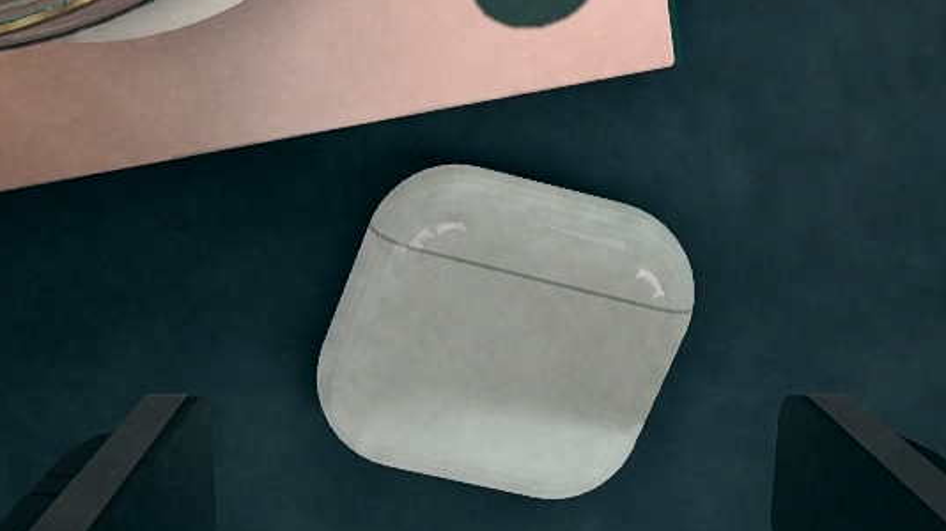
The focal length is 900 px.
<question>What's the fingertip-to-target distance if the target is point (587,227)?</question>
<answer>I estimate 0.039 meters.</answer>
<question>What's the approach-axis offset to point (390,6) from the fingertips?</question>
<answer>Roughly 0.022 meters.</answer>
<question>What left-right and up-down translation of the end effector aligns it with point (390,6), leaving depth alone?</question>
<answer>0.014 meters to the left and 0.058 meters up.</answer>
